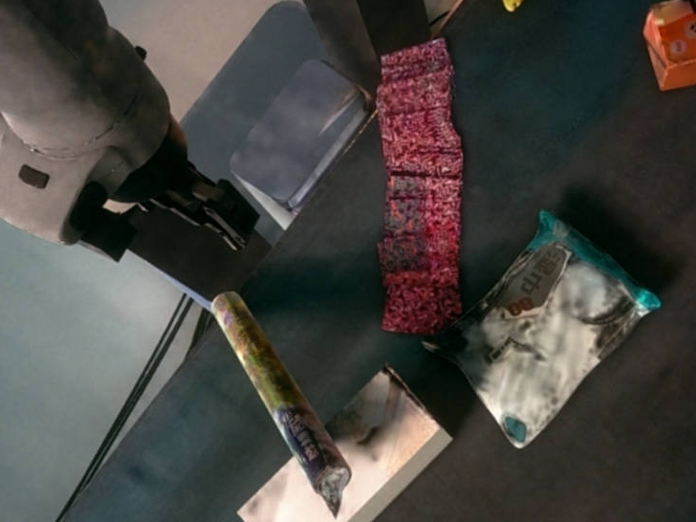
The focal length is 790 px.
the pink mottled strip at (411,112) depth value: 1.007m
lens-to-spot at (485,267) distance: 0.927m
further back: the spot at (474,26) or the spot at (498,323): the spot at (474,26)
depth reading for the spot at (544,21): 1.007m
camera depth of the spot at (695,91): 0.931m
the spot at (649,157) depth value: 0.920m
lens-to-spot at (181,58) distance: 2.029m
